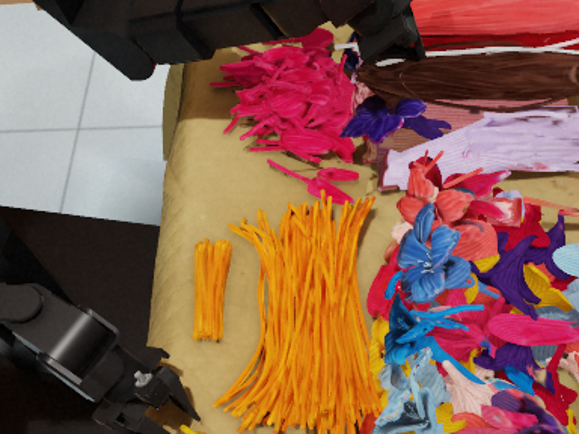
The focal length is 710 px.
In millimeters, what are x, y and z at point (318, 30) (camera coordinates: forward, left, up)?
(1198, -50, 316)

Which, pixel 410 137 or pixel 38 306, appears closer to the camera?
pixel 38 306

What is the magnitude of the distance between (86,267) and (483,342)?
1051mm

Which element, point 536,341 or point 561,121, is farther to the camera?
point 561,121

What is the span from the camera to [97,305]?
5.076 feet

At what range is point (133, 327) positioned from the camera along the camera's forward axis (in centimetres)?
151.2

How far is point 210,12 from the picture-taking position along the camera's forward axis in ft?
2.728

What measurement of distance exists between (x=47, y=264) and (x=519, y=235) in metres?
1.102

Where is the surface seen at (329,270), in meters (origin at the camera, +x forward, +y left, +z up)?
(0.922, -0.052, -0.070)

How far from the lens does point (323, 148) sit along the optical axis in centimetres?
104.7

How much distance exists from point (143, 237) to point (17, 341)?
79.4 centimetres

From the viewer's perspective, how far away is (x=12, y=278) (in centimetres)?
131.2

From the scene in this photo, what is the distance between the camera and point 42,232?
1655mm

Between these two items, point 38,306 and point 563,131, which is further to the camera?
point 563,131

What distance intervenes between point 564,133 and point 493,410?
1.372 ft

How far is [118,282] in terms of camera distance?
1.572 metres

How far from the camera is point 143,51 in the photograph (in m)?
0.915
